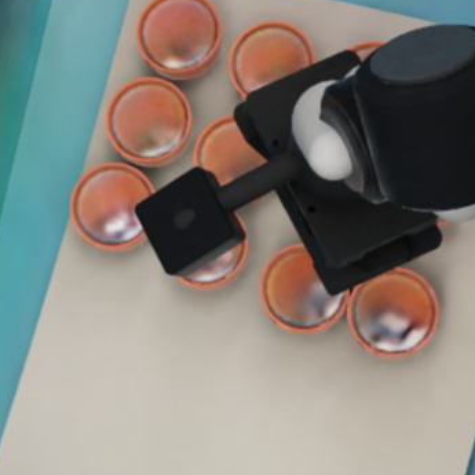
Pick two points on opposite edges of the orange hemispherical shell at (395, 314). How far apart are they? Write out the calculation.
Actual size ≈ 5.6 cm
Edges: (354, 334), (436, 296)
Size in the image = √((436 - 354)² + (334 - 296)²) = 90 px
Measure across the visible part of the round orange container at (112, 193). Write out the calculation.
Actual size ≈ 5.8 cm
Edges: (103, 250), (118, 162)
Size in the image = √((118 - 103)² + (250 - 162)²) = 89 px
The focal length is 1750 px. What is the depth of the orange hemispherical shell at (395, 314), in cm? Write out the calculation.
Depth = focal length · actual size / size in the image = 1750 · 5.6 / 90 = 108.9 cm
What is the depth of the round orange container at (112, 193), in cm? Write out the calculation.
Depth = focal length · actual size / size in the image = 1750 · 5.8 / 89 = 114.0 cm
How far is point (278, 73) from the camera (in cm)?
112.5
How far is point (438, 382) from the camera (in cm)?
110.3
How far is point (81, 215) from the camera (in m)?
1.126
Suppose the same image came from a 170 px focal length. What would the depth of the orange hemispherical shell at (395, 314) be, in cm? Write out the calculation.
Depth = focal length · actual size / size in the image = 170 · 5.6 / 90 = 10.6 cm
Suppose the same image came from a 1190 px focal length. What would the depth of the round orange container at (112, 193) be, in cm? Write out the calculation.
Depth = focal length · actual size / size in the image = 1190 · 5.8 / 89 = 77.6 cm
